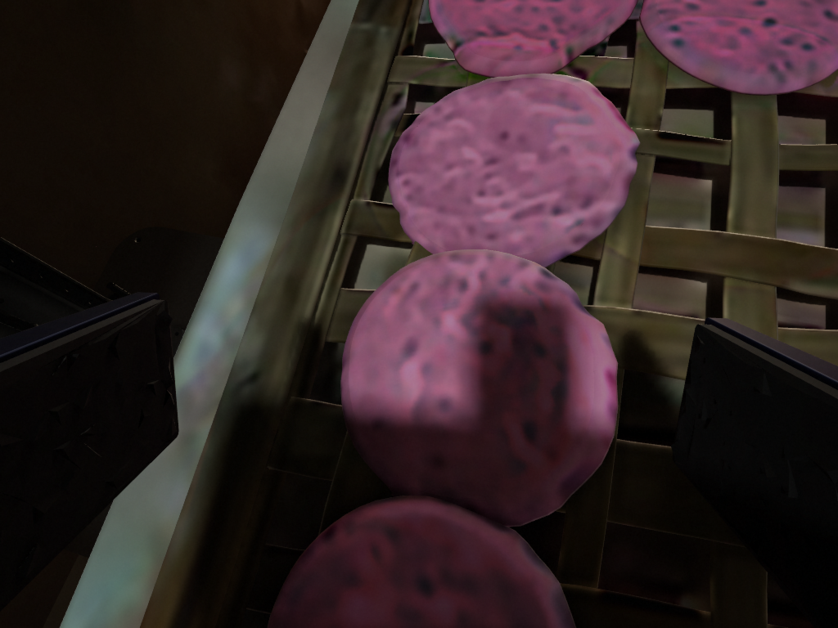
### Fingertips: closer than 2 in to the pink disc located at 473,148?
no

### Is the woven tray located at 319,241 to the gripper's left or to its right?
I'm going with left.

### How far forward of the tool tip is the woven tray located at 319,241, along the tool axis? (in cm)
Looks like 8.9 cm.

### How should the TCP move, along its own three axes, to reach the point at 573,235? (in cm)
Go 4.4 cm right, 1.7 cm up and 7.9 cm forward.

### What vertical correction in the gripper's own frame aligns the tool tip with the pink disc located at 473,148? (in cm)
Move 4.5 cm up.

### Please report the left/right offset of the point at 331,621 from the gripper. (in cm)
Maybe 2.4 cm left.

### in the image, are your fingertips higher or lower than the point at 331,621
In the image, the fingertips appear higher than the point at 331,621.

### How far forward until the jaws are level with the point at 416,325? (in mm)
About 64 mm along the axis.

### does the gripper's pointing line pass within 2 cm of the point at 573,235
no

